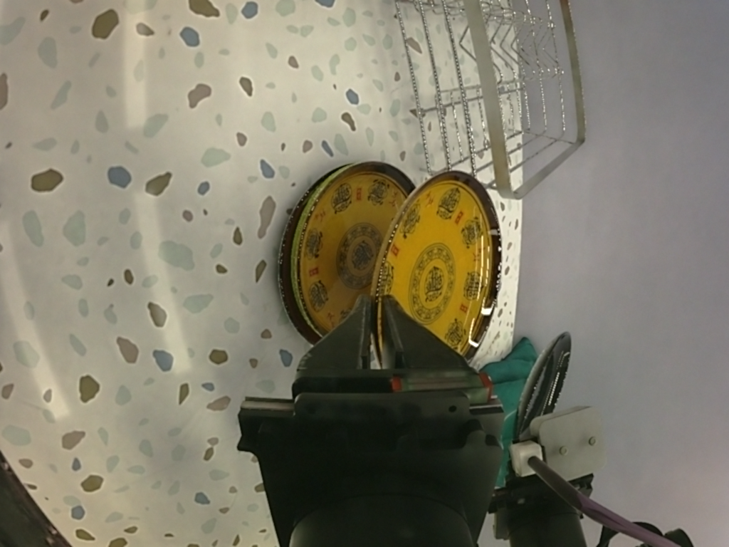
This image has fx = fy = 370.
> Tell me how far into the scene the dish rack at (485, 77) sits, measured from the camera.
roughly 24.1 cm
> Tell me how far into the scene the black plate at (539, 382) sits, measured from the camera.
roughly 37.3 cm
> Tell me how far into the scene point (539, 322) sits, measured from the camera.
roughly 64.3 cm
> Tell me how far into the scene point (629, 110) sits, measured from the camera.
roughly 42.8 cm
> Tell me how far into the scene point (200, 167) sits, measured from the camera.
roughly 21.7 cm
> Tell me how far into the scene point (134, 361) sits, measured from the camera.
roughly 20.5 cm
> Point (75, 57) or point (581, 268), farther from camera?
point (581, 268)
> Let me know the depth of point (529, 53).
roughly 51.0 cm
